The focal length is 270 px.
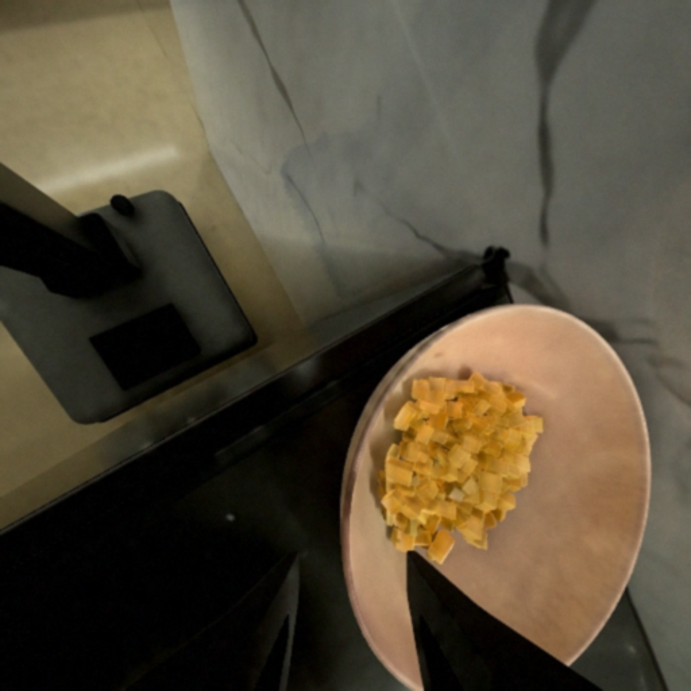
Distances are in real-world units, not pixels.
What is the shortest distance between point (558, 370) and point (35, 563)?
275mm

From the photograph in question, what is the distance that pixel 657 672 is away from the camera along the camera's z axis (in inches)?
9.58

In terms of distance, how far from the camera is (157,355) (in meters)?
0.680

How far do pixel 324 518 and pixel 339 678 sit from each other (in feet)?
0.306

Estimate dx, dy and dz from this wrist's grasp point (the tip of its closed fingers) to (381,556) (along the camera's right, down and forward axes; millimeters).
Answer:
(16, 35, 50)

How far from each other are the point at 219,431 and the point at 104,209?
0.823m

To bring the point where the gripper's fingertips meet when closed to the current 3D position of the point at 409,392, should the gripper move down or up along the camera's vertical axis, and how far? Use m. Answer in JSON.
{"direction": "up", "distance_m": 0.045}

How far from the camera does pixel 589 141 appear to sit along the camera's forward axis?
4.63 inches

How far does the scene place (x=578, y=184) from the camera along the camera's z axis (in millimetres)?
128

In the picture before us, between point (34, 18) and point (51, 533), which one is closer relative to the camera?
point (51, 533)

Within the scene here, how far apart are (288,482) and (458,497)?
0.088 meters

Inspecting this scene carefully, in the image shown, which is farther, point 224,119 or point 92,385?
point 92,385

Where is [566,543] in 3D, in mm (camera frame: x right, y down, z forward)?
(130, 116, 157)

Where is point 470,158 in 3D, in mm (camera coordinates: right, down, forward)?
(77, -116, 165)

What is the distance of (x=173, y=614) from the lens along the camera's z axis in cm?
12.7

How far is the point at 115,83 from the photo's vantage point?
0.812m

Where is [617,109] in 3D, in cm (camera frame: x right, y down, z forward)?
(10.9, -9.4, 10.7)

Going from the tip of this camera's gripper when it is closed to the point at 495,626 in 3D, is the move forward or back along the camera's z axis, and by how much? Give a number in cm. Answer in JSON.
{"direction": "back", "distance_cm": 3.7}

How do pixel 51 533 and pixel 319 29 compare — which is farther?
pixel 319 29

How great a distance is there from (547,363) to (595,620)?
0.128 metres

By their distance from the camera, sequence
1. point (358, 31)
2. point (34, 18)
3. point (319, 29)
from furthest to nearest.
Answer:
point (34, 18) → point (319, 29) → point (358, 31)

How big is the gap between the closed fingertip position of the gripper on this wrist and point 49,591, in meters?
0.135

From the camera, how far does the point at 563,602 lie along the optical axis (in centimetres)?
14.2

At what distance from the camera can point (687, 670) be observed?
0.698ft

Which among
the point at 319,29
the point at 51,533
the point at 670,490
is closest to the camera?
the point at 51,533

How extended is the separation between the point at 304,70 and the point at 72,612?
420mm

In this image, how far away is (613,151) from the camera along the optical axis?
0.371 ft
